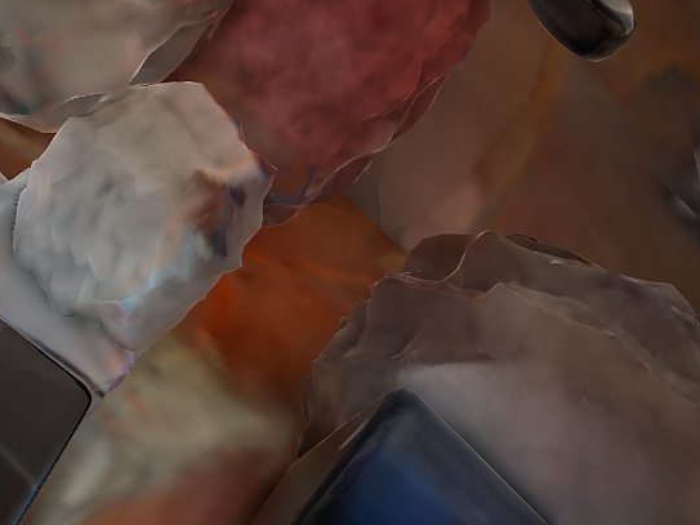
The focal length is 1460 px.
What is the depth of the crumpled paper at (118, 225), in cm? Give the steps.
Actual span ~ 12.0 cm
Opposite edges: (45, 291), (236, 120)
Span in the image = sqrt((236 - 45)**2 + (291 - 120)**2) = 256 px
Distance from the camera = focal length * actual span / span in the image = 1460 * 12.0 / 256 = 68.4 cm
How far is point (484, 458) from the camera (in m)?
0.677
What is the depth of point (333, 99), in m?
0.742
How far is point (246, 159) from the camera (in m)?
0.684
